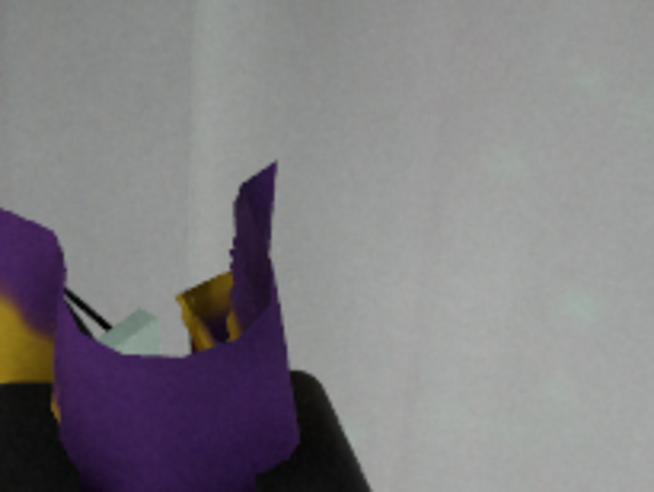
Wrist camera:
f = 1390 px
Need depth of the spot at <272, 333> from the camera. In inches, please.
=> 3.0 inches.
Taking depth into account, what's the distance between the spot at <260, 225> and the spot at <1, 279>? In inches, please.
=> 0.7 inches.
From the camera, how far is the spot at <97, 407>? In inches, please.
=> 2.9 inches.
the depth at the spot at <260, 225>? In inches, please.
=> 3.4 inches.
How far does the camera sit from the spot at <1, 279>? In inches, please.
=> 3.4 inches.
